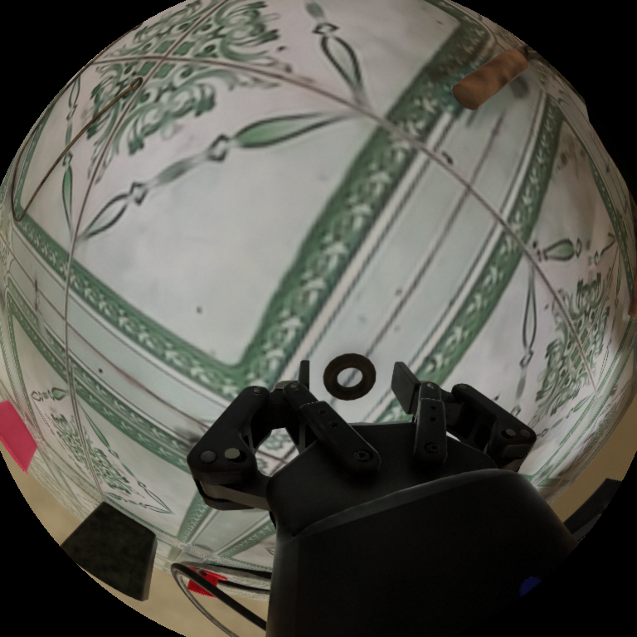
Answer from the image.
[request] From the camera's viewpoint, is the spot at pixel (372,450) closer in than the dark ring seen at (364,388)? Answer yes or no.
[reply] yes
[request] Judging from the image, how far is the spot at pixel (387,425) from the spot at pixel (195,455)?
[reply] about 7.4 centimetres
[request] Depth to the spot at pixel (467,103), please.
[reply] about 10.3 centimetres
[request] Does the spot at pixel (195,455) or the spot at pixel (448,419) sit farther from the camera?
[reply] the spot at pixel (448,419)
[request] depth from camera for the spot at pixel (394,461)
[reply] about 6.8 centimetres
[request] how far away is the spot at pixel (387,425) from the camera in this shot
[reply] about 8.9 centimetres
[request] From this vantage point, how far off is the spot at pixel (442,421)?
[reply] about 7.9 centimetres
